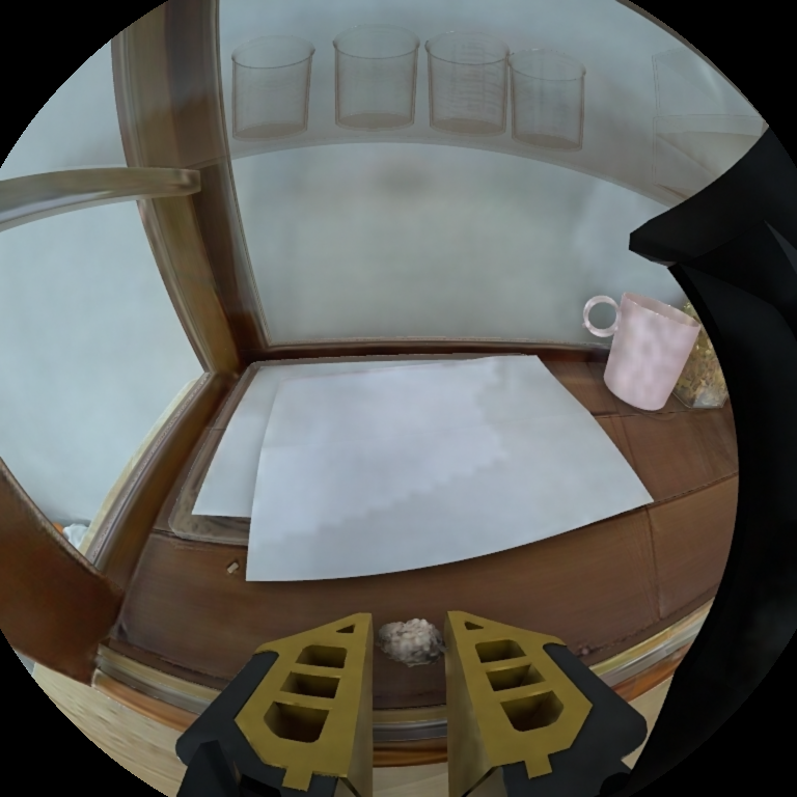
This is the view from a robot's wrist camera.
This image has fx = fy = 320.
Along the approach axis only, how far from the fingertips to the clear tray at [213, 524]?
5.0 centimeters.
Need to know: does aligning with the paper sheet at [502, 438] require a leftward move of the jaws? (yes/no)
No.
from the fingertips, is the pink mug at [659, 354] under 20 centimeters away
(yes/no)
No.
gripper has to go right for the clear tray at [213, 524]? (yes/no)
No.
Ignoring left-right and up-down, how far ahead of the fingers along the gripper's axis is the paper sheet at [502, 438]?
10.7 centimeters.
